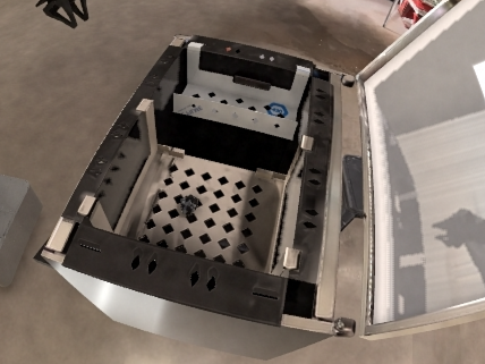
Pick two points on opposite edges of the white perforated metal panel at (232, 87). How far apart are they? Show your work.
True size ≈ 23.2 cm
Edges: (187, 77), (299, 103)
Apparent size = √((299 − 187)² + (103 − 77)²) = 115 px
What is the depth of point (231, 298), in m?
0.328
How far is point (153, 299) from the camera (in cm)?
34.5
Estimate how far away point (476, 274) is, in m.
0.249
